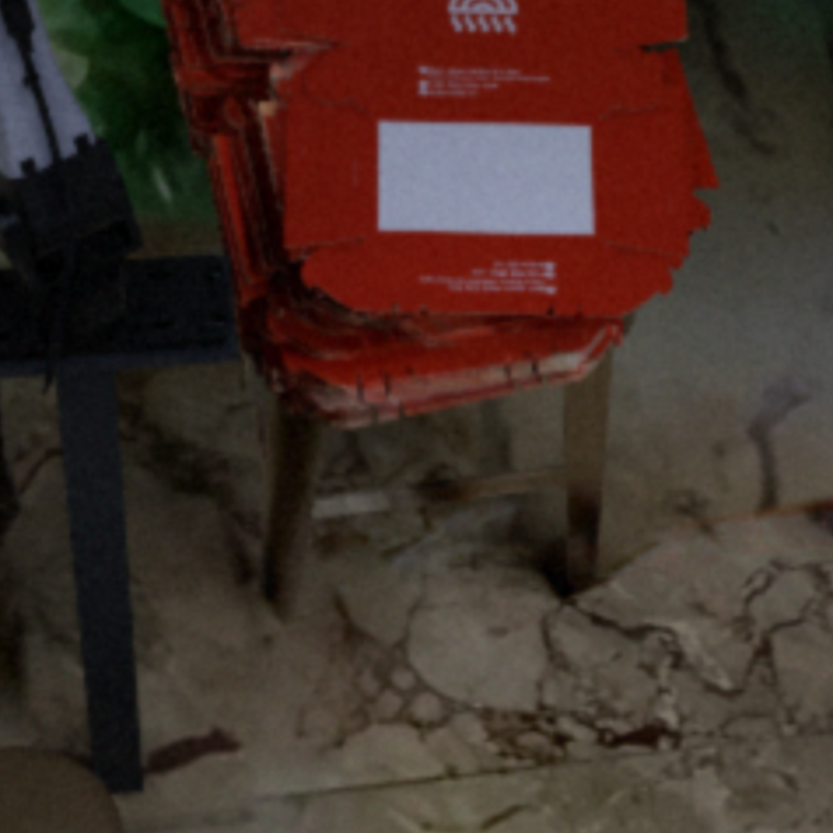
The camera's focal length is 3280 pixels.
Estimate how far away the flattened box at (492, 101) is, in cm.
253.2
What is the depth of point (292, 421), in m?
2.674
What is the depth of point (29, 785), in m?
2.391
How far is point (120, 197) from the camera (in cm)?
213.8
